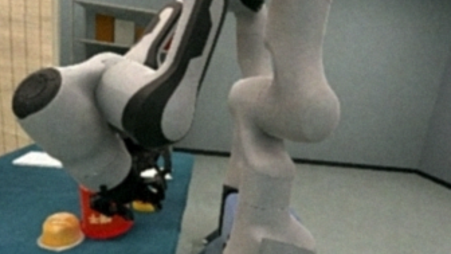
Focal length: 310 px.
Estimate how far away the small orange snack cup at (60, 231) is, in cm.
68.3
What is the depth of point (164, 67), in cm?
39.4
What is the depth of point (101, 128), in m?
0.423
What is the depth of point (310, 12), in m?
0.524
